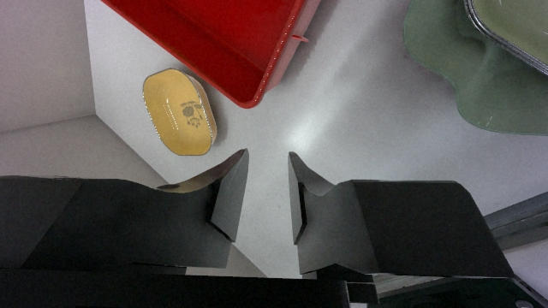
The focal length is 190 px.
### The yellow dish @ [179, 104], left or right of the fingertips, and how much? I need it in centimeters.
17.7 cm left

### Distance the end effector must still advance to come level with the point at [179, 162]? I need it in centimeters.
around 14.1 cm

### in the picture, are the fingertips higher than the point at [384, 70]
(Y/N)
N

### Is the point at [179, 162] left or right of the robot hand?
left

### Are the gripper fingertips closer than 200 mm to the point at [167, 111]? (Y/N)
N

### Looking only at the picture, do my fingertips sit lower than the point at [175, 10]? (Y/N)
Y

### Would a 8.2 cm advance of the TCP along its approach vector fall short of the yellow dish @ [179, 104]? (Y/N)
Y

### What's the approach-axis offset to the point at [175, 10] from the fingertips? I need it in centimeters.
around 23.7 cm

